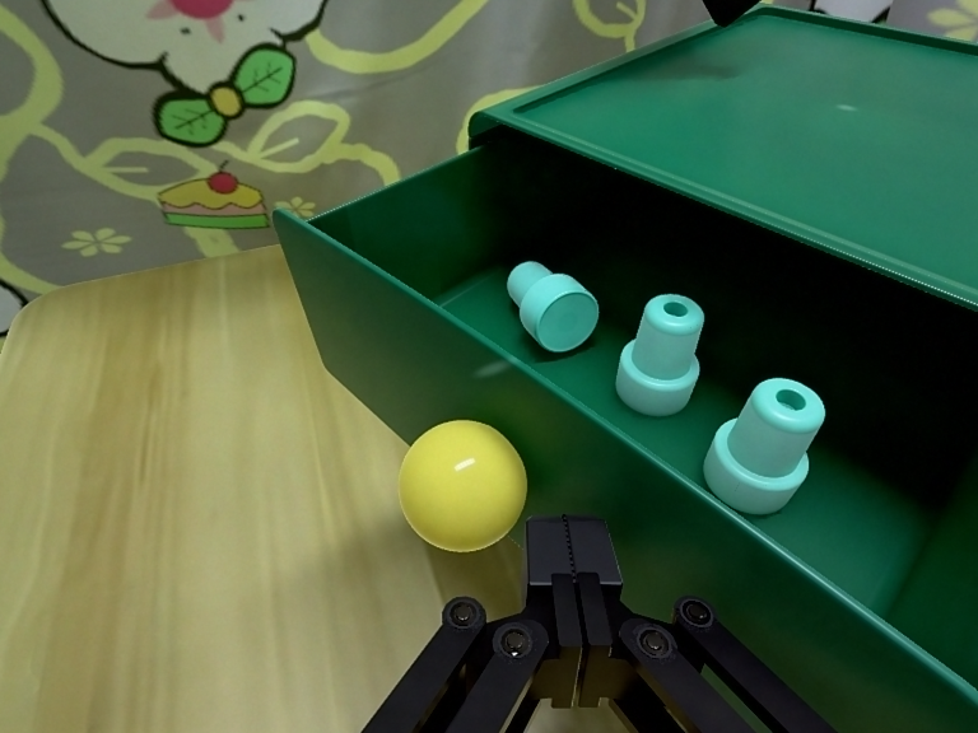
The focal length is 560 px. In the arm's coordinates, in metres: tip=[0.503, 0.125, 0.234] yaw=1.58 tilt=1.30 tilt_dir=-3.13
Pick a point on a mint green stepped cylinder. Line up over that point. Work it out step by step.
Mint green stepped cylinder: pixel (564, 303)
Going straight down, the gripper lands at: (525, 724)
Gap right in the picture ≈ 0.012 m
Gap up in the picture ≈ 0.093 m
Picture right, in the arm's axes = (cos(yaw), sin(yaw)) = (cos(1.58), sin(1.58)) = (-0.009, 1.000)
Picture up, in the arm's axes = (-sin(yaw), cos(yaw)) = (-1.000, -0.009)
Move = gap right · picture right + gap up · picture up = 0.012 · (-0.009, 1.000) + 0.093 · (-1.000, -0.009) = (-0.093, 0.011) m
Target = tip + move = (0.503, 0.125) + (-0.093, 0.011) = (0.410, 0.136) m
Distance to move = √((-0.093)² + 0.011²) = 0.094 m
Lined up already (within 0.02 m)? 0.094 ≥ 0.02, so no
